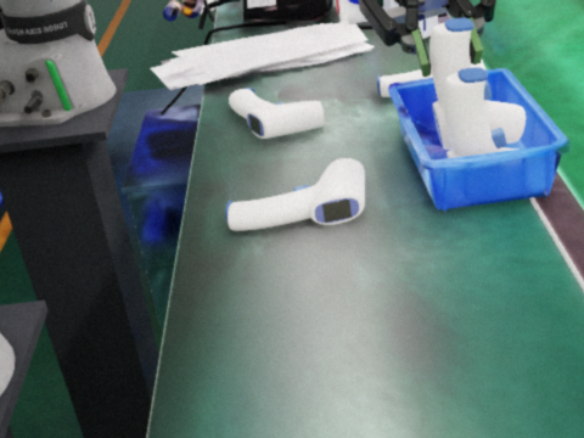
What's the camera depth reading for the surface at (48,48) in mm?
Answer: 1052 millimeters
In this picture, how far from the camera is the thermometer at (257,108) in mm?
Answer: 968 millimeters
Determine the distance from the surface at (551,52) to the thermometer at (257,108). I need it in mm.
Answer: 494 millimeters
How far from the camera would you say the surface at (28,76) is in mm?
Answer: 1049 millimeters
